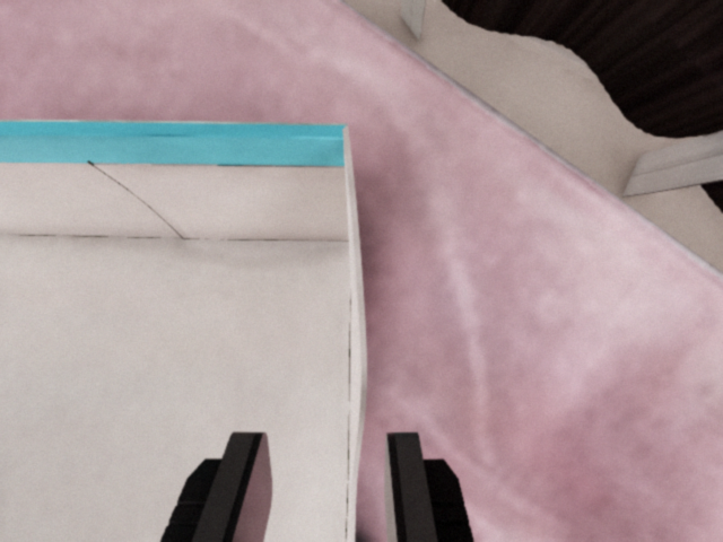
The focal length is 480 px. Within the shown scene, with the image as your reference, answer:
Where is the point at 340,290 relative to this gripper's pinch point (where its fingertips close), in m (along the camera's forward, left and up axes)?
(0.114, 0.002, 0.037)

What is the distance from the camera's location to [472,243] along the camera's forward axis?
0.838 ft

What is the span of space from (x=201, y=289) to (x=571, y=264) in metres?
0.189

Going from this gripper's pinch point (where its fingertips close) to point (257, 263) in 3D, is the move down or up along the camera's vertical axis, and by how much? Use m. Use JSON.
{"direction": "up", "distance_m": 0.049}

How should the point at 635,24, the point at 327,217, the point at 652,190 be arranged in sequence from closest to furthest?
the point at 327,217 < the point at 635,24 < the point at 652,190

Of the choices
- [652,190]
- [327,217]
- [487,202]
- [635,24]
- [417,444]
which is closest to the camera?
[417,444]

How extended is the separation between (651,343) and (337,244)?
17.8 centimetres

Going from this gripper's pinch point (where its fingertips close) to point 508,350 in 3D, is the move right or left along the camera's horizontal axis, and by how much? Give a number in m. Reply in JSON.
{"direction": "right", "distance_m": 0.088}

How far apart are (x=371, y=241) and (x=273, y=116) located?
85 millimetres

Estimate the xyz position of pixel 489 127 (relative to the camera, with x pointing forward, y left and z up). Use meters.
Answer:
(0.248, -0.067, 0.075)

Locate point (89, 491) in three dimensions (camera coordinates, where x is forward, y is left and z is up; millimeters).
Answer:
(201, 115, -93)

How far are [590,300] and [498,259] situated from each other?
5.4cm

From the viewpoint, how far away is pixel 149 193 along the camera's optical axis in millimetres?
176

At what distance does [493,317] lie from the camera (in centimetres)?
26.0

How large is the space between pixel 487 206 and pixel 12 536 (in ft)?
0.863

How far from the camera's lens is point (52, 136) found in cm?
13.3

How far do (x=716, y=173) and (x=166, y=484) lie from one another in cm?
77.3

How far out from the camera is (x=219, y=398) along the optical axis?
0.206 meters

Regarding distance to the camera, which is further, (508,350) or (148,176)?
(508,350)

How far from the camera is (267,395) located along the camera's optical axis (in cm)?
20.5

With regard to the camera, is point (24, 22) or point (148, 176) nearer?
point (148, 176)

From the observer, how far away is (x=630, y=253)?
25.2 cm

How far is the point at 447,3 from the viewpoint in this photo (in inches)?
27.57

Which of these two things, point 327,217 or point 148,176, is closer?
point 148,176

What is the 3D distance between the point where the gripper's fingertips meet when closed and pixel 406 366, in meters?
0.167

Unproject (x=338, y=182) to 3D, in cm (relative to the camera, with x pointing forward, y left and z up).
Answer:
(15.6, 0.8, 2.9)

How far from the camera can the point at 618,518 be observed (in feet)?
0.865
